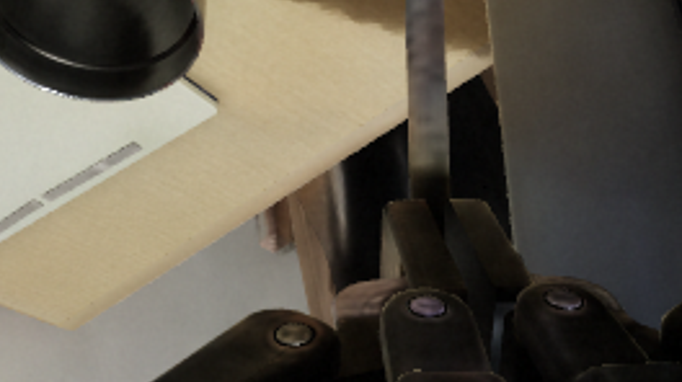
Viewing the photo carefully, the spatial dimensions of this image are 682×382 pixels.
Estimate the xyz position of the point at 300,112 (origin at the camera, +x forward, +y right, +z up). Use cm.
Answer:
(64.3, -2.8, 5.4)

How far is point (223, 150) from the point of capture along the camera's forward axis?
674 mm

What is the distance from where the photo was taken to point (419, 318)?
12.5cm

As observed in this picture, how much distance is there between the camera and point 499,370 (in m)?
0.14

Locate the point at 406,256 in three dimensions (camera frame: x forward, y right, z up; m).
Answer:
(0.148, 0.010, -0.010)

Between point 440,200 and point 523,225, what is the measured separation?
16.9 centimetres

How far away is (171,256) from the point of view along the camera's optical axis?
0.79 meters

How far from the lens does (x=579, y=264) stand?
0.969 ft

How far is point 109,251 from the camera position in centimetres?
77.9

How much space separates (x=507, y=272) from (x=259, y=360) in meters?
0.04

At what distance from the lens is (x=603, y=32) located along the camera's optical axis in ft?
1.05

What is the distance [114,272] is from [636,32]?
0.59 meters

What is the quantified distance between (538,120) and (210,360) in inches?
9.92

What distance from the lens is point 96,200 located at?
0.72 m

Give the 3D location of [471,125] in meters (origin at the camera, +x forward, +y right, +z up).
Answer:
(0.763, 0.104, 0.053)

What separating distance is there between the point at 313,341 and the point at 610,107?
21.0cm

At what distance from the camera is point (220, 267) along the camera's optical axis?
108.5 cm
